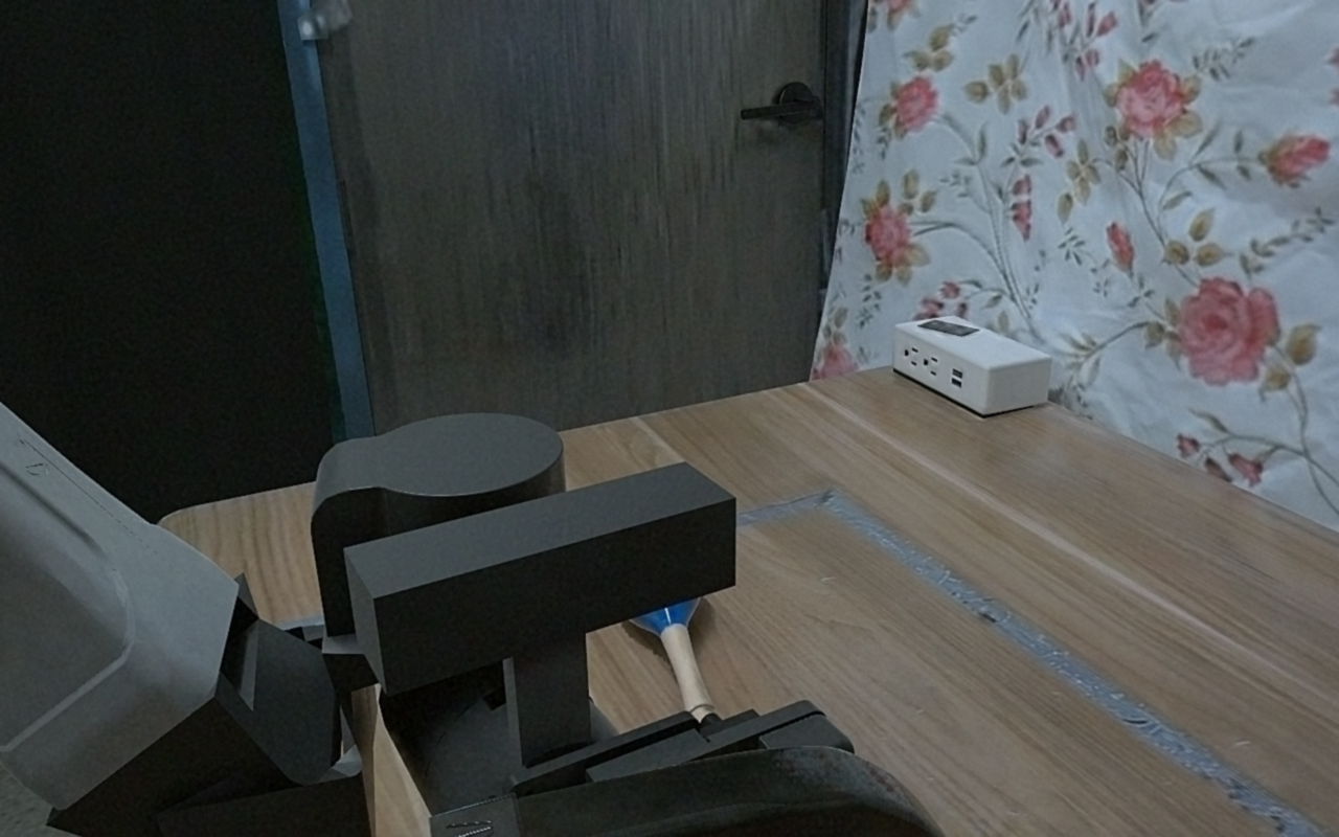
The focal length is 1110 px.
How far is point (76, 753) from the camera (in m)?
0.285
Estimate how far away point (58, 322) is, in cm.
178.4
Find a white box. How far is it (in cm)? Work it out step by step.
Position in the image: (978, 374)
Edge pixels: (893, 335), (1046, 399)
Size in the image = √((1046 − 893)² + (399 − 335)²) = 166 px
True size ≈ 15.5 cm
Distance from the camera = focal length × true size ÷ size in the image = 1110 × 15.5 ÷ 166 = 103.6 cm
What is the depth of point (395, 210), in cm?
202.6
